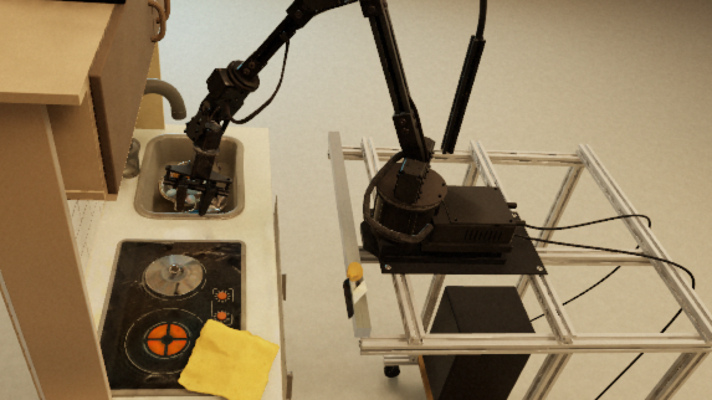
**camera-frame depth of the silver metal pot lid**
The range from the camera to the silver metal pot lid is 894 millimetres.

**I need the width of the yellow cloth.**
For the yellow cloth, the width is 102 millimetres.

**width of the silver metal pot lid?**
The estimated width of the silver metal pot lid is 83 millimetres.

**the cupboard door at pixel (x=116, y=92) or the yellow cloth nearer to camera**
From the camera's viewpoint, the closer of the cupboard door at pixel (x=116, y=92) and the yellow cloth is the cupboard door.

